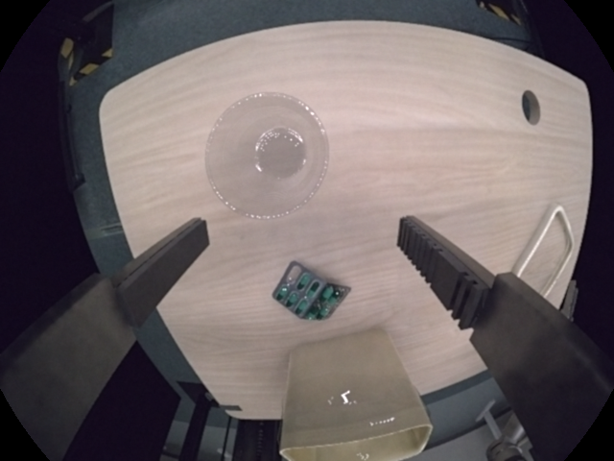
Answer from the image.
From the wrist camera view, how far is the clear plastic cup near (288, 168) from the fingertips, in metres?
Answer:
0.136 m
The cream square bin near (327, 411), relative to the gripper: left side or right side?
Answer:
right
How much up-down offset separates the cream square bin from the TCP's approach line in the tool frame, in metres?
Answer:
0.192 m down
How much lateral travel brings the tool tip in line with point (342, 315), in metres?
Answer:
0.045 m right
Determine the axial distance between the fingertips and the cream square bin. (Unit: metres)
Answer:
0.022 m
distance gripper fingertips→point (493, 80), in metres?
Answer:
0.299 m
Point (484, 201) left of the gripper?
Answer:
nope
